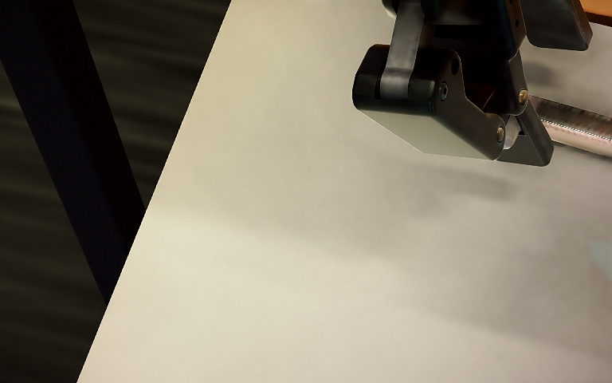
For point (282,66) versus point (48,113), the deeper object is point (48,113).
For point (24,128) versus point (391,271), the deeper object is point (24,128).
The depth of point (235,150) is 71 cm.
Seen from the camera, point (281,303) lies at a depth of 68 cm.
The camera sees point (374,154) at a depth of 71 cm.
